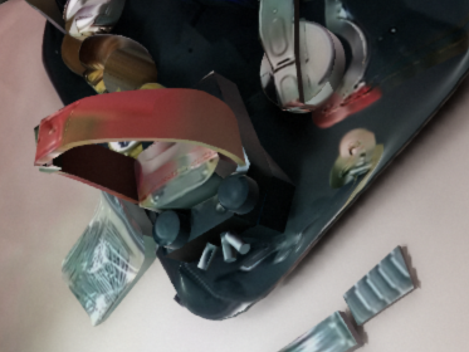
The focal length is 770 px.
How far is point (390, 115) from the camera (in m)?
0.292
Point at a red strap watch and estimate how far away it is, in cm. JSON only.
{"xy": [169, 166], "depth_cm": 29.1}
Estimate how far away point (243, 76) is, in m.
0.344
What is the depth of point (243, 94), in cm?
34.1
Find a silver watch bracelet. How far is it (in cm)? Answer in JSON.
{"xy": [327, 338], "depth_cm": 27.8}
